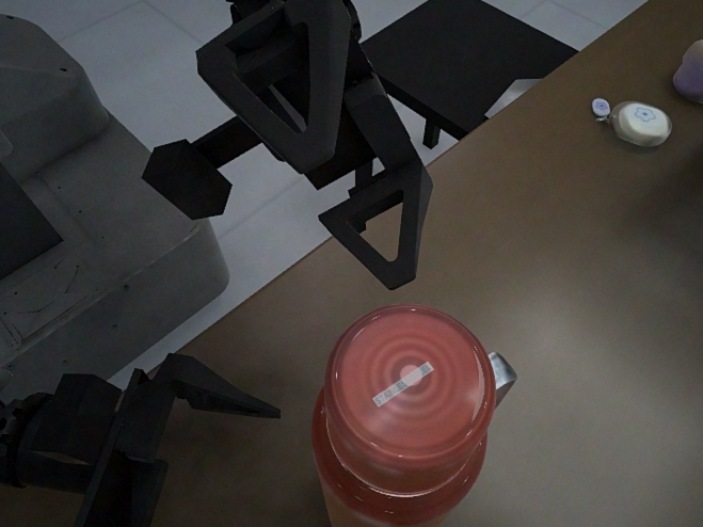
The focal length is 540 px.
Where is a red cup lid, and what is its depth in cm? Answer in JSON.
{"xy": [412, 382], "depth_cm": 18.8}
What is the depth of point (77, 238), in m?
0.80
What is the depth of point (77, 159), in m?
0.88
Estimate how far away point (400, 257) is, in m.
0.27
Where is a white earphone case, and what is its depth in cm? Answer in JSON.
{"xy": [632, 115], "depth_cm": 60.7}
